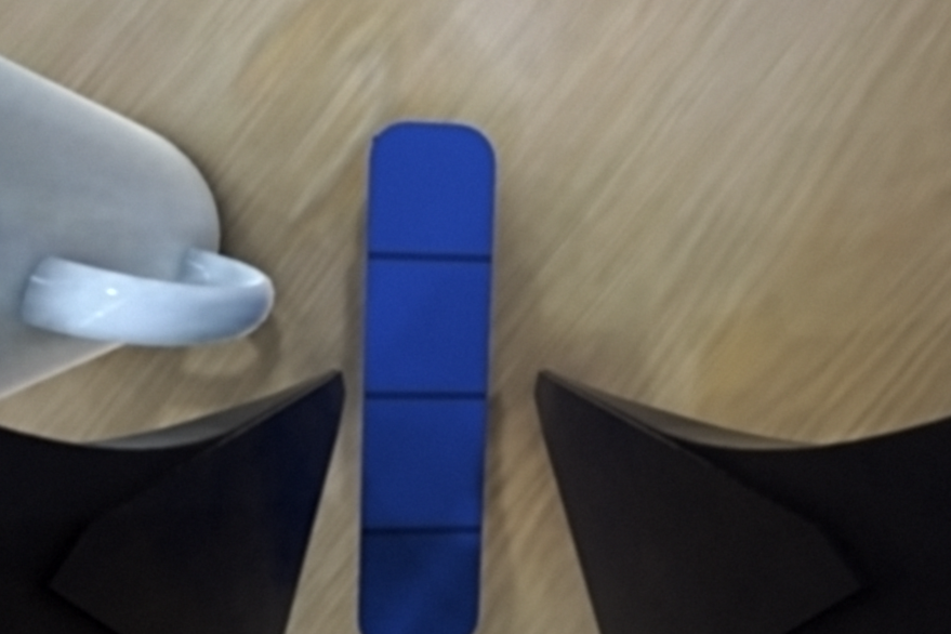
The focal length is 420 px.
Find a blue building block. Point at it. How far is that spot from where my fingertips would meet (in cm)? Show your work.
Where the fingertips would meet: pixel (440, 381), depth: about 12.8 cm
Blue building block: pixel (414, 462), depth: about 9.8 cm
Ahead = object depth - fingertip depth = 9.8 - 12.8 = -3.0 cm
Right of the fingertips: about -0.6 cm
Down from the fingertips: about 1.0 cm
Distance = sqrt(ahead^2 + right^2 + down^2) = sqrt((-3.0)^2 + (-0.6)^2 + 1.0^2) = 3.2 cm
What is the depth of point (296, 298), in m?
0.151
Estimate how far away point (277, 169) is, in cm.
14.8
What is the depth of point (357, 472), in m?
0.155
